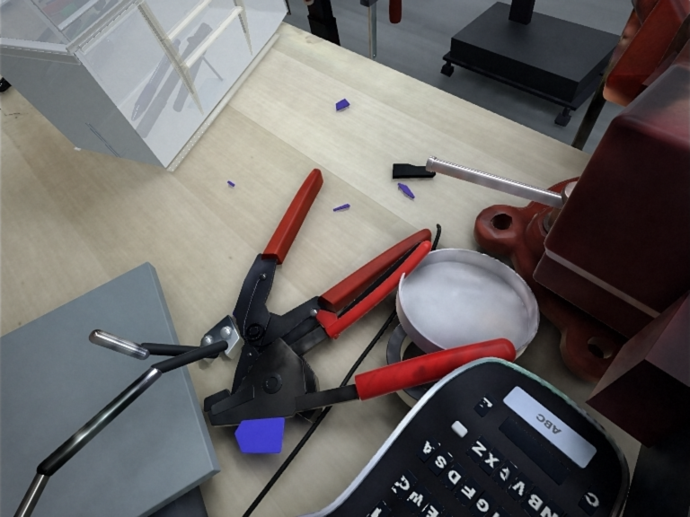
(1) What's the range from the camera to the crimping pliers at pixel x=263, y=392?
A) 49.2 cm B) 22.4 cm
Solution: B
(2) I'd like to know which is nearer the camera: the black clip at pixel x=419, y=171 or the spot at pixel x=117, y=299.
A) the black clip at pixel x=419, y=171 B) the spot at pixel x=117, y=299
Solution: B
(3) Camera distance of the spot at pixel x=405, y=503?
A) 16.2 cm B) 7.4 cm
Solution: A
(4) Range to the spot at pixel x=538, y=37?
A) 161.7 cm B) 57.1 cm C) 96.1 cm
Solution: A
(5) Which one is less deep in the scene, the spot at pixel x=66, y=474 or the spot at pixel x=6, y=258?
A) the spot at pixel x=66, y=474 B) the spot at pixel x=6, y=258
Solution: A
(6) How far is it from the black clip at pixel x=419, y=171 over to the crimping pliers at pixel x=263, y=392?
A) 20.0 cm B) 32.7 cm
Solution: A
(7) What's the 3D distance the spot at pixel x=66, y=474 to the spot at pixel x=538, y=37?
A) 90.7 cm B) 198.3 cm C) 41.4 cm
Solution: B
